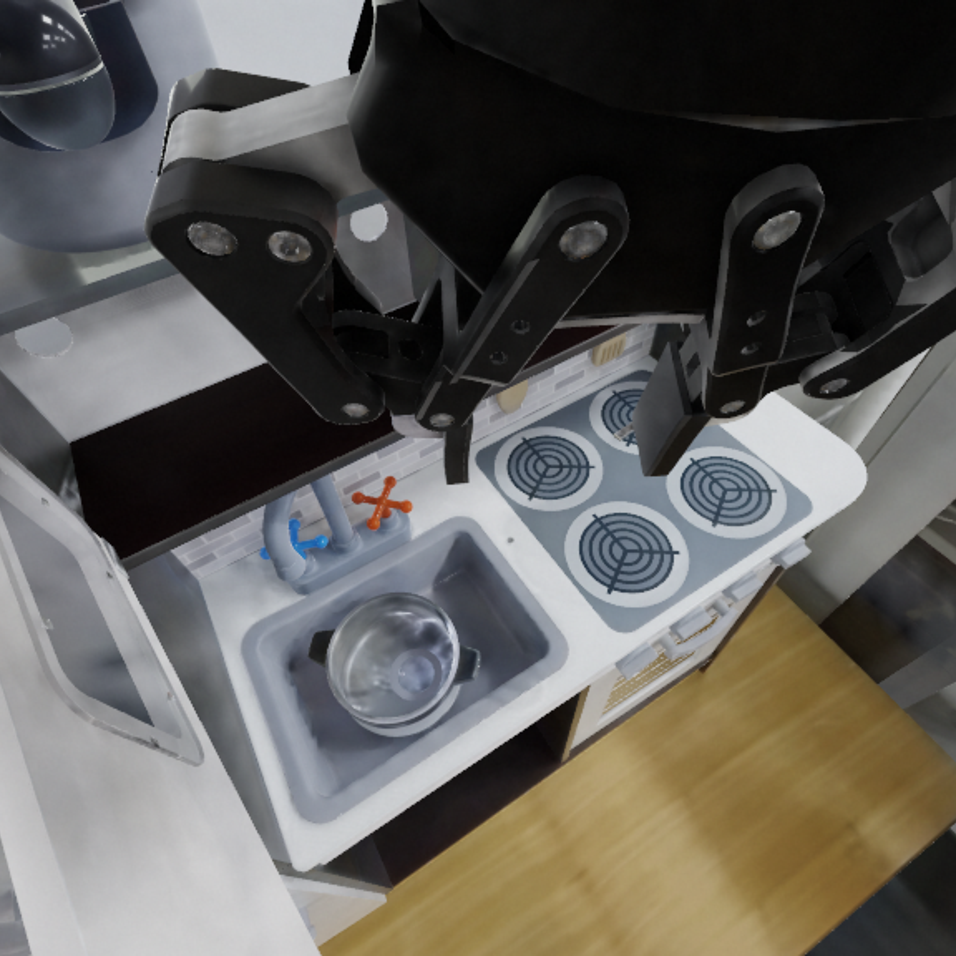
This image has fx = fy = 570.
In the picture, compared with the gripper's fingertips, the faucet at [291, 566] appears lower.
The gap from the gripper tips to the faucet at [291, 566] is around 31.6 cm.
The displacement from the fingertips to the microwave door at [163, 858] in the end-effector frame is 11.2 cm to the left, 11.1 cm down and 3.6 cm forward.
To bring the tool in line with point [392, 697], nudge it left.
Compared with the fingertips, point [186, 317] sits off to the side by 21.8 cm to the left.
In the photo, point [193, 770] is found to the left of the gripper.
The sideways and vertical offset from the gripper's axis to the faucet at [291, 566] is 15.9 cm to the left and 3.3 cm up.
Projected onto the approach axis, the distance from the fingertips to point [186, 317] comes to 16.3 cm.
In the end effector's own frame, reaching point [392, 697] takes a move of 9.6 cm to the left, 5.5 cm down and 43.4 cm forward.
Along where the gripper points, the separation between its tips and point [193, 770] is 10.0 cm.
